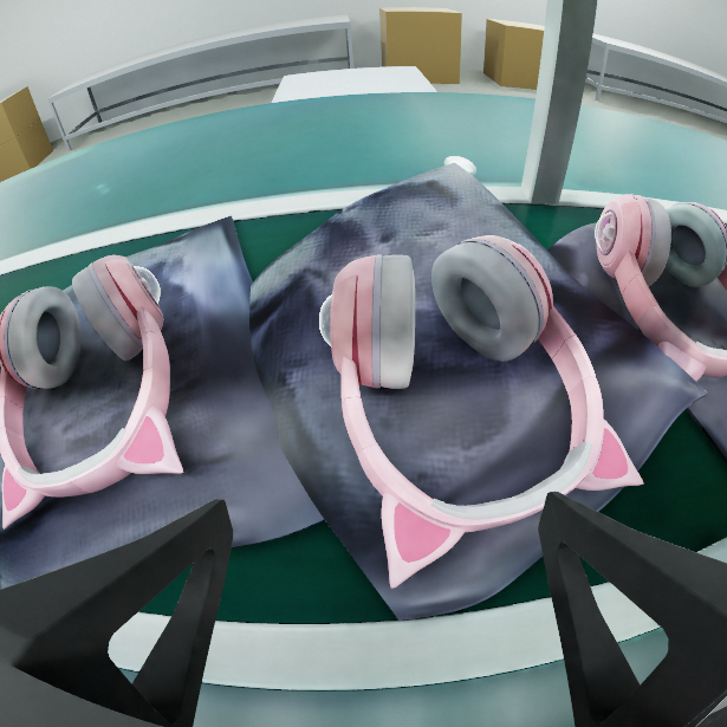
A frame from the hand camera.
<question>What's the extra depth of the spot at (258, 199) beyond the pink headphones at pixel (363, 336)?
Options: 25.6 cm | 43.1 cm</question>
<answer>25.6 cm</answer>
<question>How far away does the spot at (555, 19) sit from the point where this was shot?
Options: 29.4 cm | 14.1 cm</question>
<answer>29.4 cm</answer>
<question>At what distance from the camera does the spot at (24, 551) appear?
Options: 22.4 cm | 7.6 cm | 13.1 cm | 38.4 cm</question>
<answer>22.4 cm</answer>
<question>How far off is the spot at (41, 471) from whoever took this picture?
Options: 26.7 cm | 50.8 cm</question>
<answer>26.7 cm</answer>
